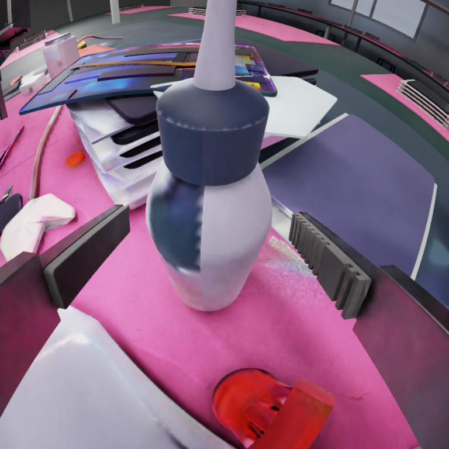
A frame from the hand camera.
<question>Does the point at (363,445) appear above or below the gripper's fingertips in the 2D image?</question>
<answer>Below.</answer>
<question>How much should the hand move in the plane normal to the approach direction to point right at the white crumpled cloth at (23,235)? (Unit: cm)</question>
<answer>Left 16.8 cm; down 2.7 cm.</answer>
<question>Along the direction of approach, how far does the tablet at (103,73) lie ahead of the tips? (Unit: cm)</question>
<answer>Roughly 12.3 cm.</answer>
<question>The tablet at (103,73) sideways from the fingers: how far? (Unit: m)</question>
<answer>Left 0.107 m.</answer>
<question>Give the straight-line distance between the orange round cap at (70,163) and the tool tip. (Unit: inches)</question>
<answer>Roughly 8.2 in.</answer>
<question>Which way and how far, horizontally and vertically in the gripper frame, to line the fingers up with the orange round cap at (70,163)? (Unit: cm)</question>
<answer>Left 15.7 cm; up 2.5 cm.</answer>
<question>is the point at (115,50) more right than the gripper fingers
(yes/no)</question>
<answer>No.</answer>
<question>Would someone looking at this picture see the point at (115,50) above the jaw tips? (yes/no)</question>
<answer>Yes.</answer>
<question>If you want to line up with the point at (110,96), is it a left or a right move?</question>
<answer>Left.</answer>
